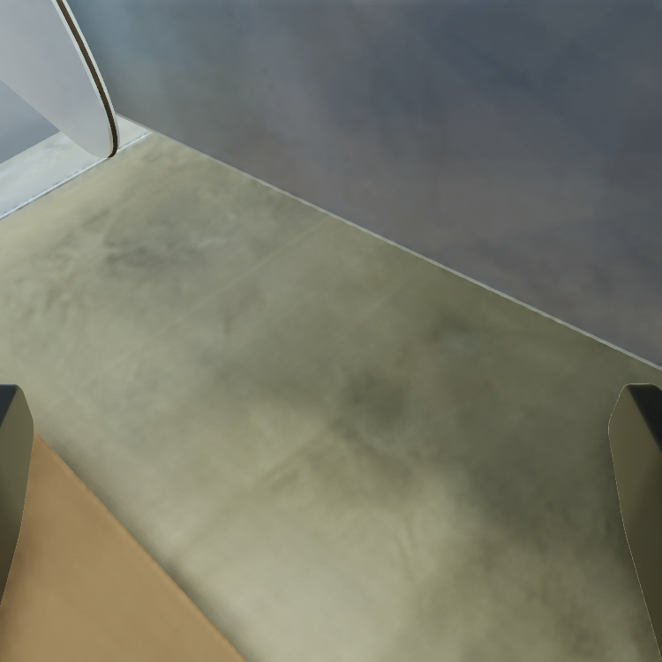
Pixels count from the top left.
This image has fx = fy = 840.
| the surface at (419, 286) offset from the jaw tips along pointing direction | 6 cm |
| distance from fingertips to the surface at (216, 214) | 10 cm |
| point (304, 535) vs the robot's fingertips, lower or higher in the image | lower |
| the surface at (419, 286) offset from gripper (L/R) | 2 cm to the right |
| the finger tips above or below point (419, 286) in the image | below |
